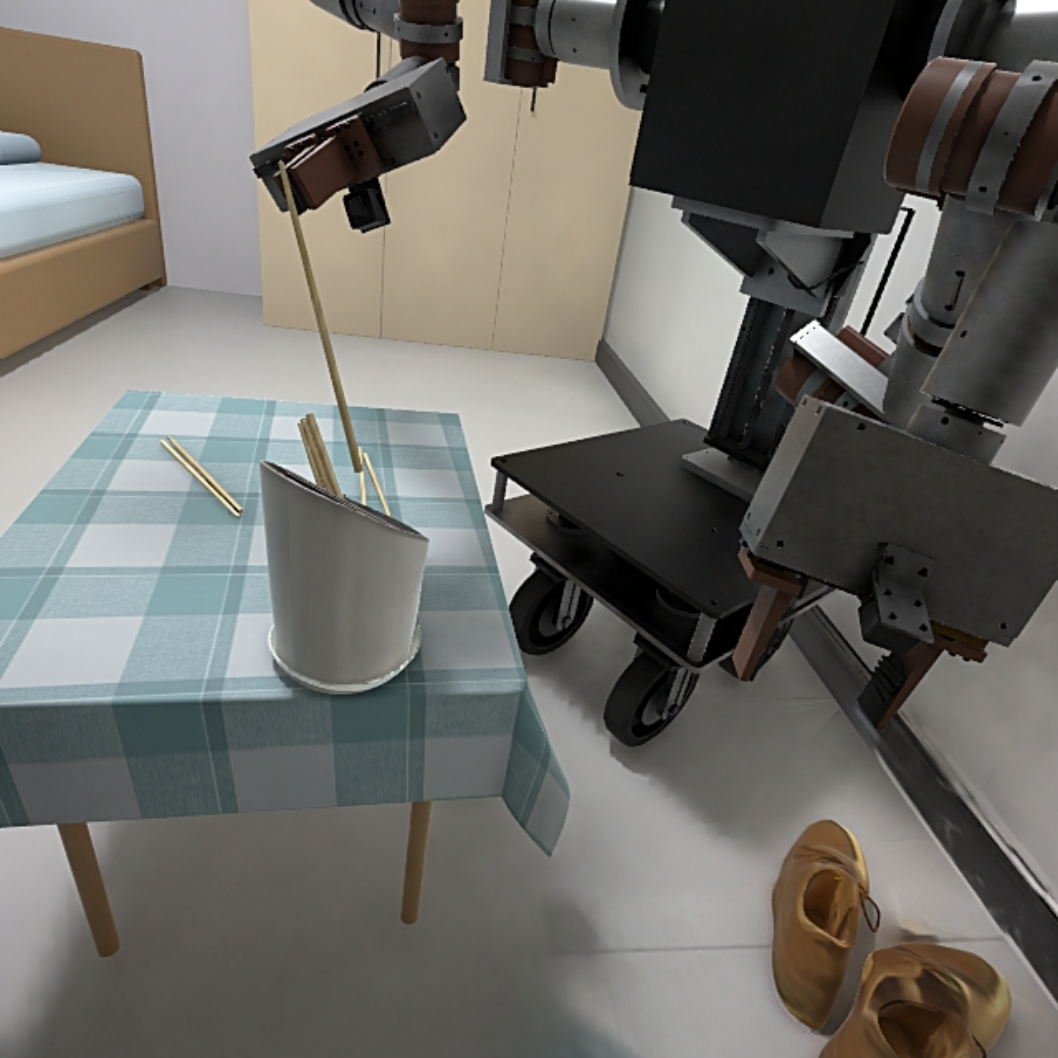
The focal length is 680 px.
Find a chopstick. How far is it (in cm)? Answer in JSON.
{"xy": [349, 430], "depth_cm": 47.0}
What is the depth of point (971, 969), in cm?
79.2
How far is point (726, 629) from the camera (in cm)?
96.4
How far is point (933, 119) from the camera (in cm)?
31.5
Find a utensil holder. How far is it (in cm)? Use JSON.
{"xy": [314, 566], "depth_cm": 45.6}
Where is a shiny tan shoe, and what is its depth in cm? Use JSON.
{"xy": [800, 966], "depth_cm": 77.3}
